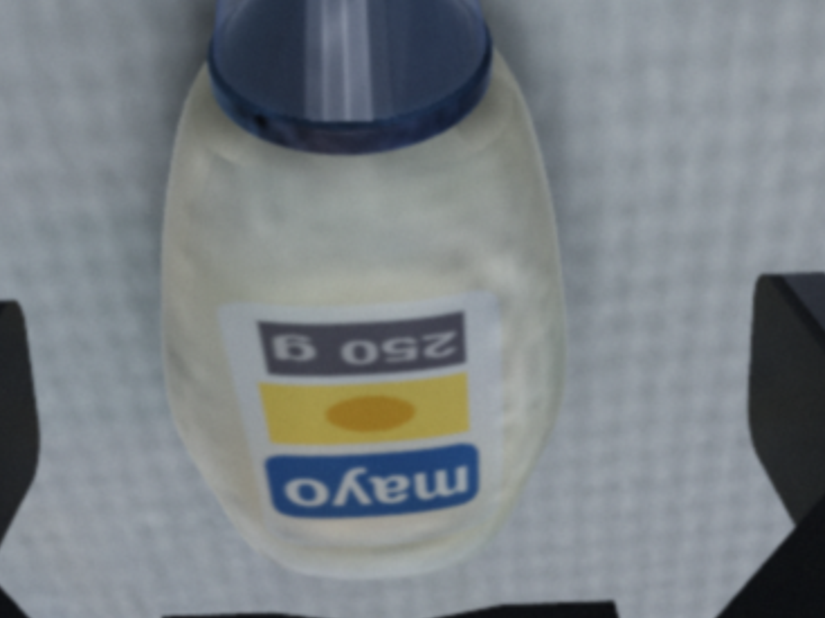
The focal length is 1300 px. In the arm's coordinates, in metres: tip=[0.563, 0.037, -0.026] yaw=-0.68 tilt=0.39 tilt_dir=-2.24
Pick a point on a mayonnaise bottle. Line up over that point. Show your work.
Mayonnaise bottle: pixel (306, 403)
Where the gripper would land: (385, 112)
Error right in the picture ≈ -0.016 m
Error up in the picture ≈ -0.063 m
Picture right, in the arm's axes = (cos(yaw), sin(yaw)) = (cos(-0.68), sin(-0.68)) = (0.778, -0.629)
Picture up, in the arm's axes = (-sin(yaw), cos(yaw)) = (0.629, 0.778)
Move = error right × picture right + error up × picture up = -0.016 × (0.778, -0.629) + (-0.063) × (0.629, 0.778) = (-0.052, -0.039) m
Target = tip + move = (0.563, 0.037) + (-0.052, -0.039) = (0.511, -0.002) m
Length of the move = √((-0.052)² + (-0.039)²) = 0.065 m
Lined up before moving (within 0.02 m)? 0.065 ≥ 0.02, so no
